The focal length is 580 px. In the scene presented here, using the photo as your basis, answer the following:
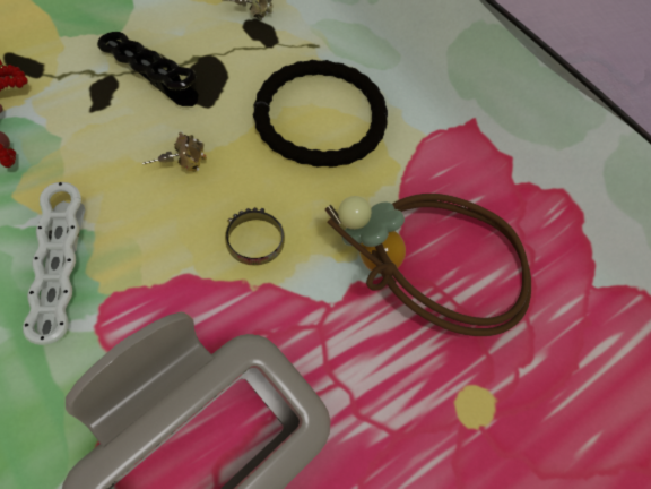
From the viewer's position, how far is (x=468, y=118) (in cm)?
24.6

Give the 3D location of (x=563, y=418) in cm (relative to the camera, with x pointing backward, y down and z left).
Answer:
(-18.7, 5.7, -7.8)

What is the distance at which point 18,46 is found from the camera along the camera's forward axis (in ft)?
0.84

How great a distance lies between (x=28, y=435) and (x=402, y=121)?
17.8cm

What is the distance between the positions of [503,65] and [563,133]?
0.128 ft

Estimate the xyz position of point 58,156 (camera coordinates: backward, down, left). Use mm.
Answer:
(-228, -33, 101)

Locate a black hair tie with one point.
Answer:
(285, 148)

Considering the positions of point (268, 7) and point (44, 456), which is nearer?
point (44, 456)

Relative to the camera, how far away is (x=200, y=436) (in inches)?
7.00

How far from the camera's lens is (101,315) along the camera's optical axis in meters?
0.20

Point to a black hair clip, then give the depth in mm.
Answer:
(190, 96), 248 mm

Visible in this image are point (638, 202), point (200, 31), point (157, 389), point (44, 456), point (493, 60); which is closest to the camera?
point (157, 389)

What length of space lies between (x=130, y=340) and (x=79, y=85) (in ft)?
0.50

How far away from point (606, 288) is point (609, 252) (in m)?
0.01

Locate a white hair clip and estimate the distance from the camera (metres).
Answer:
[67, 236], 0.199 metres

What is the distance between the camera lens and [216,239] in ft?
0.70

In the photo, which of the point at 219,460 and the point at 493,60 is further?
the point at 493,60

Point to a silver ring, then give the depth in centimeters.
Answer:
(260,213), 21.5 centimeters

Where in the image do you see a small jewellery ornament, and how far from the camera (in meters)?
[189, 144], 0.221 meters

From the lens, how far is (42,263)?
19.6 centimetres

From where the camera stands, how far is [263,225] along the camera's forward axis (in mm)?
218

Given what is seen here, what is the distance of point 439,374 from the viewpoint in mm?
192

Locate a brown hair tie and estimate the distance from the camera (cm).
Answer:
(381, 233), 19.2 cm
